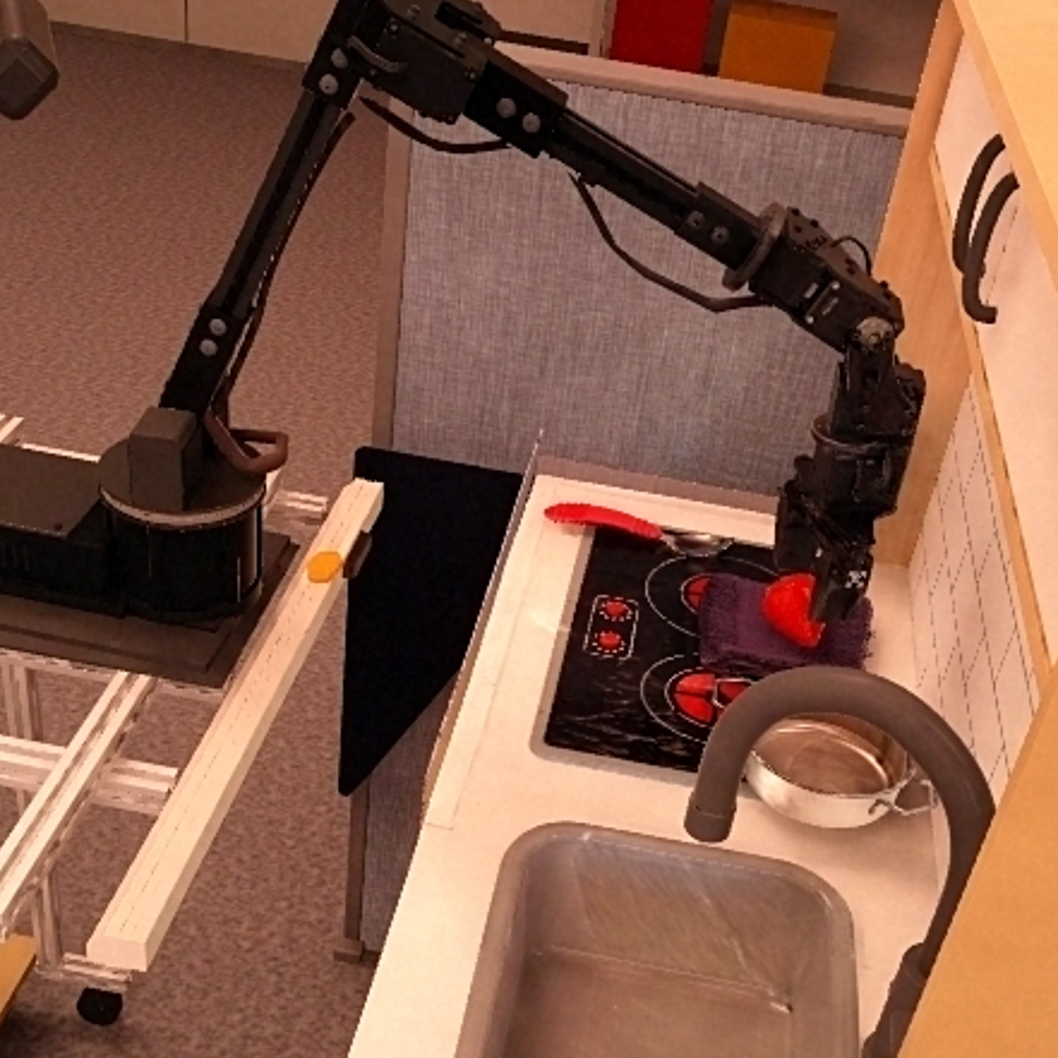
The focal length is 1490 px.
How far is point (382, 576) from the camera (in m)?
1.277
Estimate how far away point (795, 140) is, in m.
1.025
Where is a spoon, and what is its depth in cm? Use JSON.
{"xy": [644, 529], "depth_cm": 103.8}
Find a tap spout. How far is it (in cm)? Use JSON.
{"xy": [941, 761], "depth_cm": 60.0}
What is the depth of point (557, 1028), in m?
0.772
